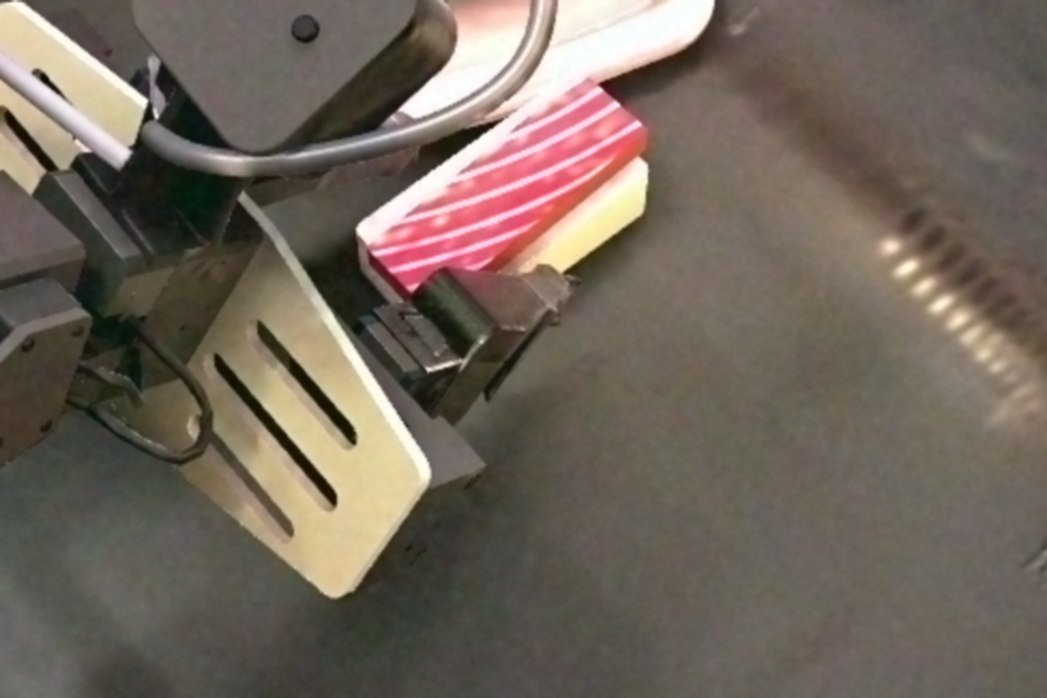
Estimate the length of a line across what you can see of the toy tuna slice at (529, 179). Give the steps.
Physical size ≈ 7.7 cm
Edges: (393, 289), (621, 106)
Apparent size = √((621 − 393)² + (289 − 106)²) = 292 px
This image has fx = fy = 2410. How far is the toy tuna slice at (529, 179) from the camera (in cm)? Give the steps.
Distance from the camera = focal length × physical size / apparent size = 2410 × 7.7 / 292 = 63.6 cm
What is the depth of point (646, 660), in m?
0.580
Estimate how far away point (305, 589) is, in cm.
59.2
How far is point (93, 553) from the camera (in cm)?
59.9
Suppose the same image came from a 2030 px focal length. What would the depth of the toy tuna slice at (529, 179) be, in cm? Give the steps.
Distance from the camera = focal length × physical size / apparent size = 2030 × 7.7 / 292 = 53.5 cm
